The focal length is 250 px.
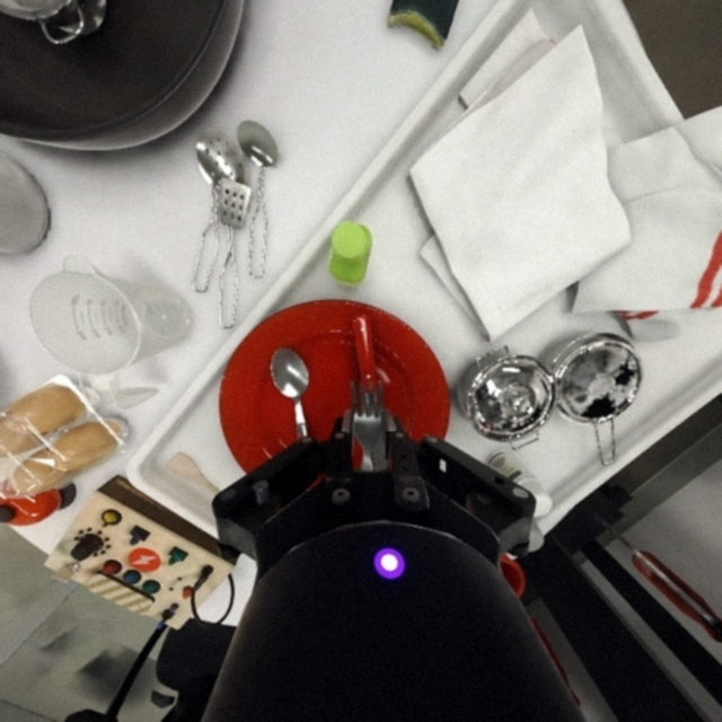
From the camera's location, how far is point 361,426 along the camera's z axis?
19.3cm

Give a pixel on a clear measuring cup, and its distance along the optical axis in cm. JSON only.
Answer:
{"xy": [105, 332], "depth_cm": 24.1}

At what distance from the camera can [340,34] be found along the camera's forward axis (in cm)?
21.9

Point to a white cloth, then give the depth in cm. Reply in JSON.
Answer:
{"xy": [513, 207], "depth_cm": 21.8}

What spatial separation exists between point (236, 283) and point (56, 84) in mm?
217

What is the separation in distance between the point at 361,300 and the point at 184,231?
0.640 ft

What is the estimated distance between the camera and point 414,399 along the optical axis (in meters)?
0.288

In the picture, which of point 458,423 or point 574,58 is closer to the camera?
point 574,58

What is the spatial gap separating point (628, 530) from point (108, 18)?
2.084 meters

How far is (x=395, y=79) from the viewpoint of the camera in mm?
228

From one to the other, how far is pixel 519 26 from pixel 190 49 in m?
0.284

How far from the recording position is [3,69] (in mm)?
216

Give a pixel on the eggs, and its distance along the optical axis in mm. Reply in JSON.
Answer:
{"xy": [44, 434], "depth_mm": 231}

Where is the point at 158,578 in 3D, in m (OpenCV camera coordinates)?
(-0.268, 0.287, 0.327)

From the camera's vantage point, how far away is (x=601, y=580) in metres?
1.139

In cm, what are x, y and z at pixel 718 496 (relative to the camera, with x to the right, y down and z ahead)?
(149.8, 57.0, 103.6)

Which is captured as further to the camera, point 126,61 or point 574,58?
point 126,61

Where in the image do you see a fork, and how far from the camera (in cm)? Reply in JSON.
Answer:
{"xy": [370, 428], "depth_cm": 19.2}

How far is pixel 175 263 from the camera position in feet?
0.857

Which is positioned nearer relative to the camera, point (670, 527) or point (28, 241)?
point (28, 241)

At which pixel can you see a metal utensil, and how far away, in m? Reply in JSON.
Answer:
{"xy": [212, 131], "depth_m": 0.218}

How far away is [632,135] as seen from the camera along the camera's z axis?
237 millimetres
